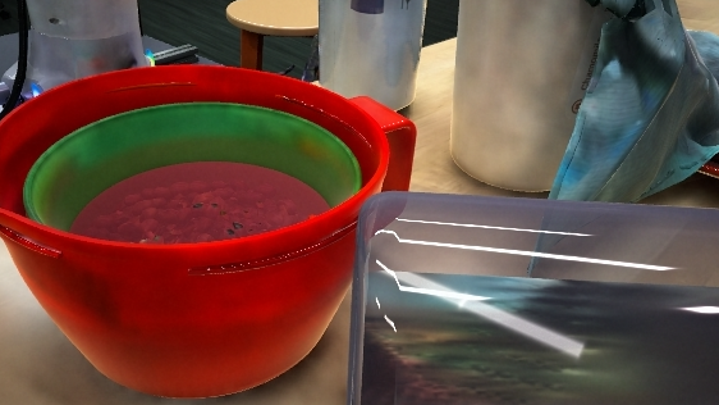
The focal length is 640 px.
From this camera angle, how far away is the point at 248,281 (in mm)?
188

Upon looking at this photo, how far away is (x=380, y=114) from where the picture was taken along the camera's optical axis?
0.277 meters

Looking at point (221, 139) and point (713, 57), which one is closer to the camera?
point (221, 139)

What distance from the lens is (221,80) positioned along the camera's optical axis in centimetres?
28.9

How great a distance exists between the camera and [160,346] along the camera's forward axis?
199 millimetres

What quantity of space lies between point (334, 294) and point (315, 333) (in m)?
0.022

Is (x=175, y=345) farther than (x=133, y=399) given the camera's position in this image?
No

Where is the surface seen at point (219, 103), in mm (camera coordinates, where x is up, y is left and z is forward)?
(44, 63, 288)

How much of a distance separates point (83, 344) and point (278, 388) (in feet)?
0.227

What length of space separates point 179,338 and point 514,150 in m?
0.221

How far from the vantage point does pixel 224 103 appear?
0.289 metres

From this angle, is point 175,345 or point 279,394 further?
point 279,394

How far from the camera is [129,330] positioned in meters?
0.194

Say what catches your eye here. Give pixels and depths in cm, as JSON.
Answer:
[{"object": "red bowl", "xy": [160, 306], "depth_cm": 18.7}, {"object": "green bowl", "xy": [232, 133], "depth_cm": 29.2}, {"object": "teal cloth", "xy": [627, 141], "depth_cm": 27.7}]

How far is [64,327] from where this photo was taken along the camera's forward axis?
0.692ft

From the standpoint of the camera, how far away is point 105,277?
181 mm

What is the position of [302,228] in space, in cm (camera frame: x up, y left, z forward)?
(-0.8, 1.6, 18.6)

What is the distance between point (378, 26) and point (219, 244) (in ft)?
0.864
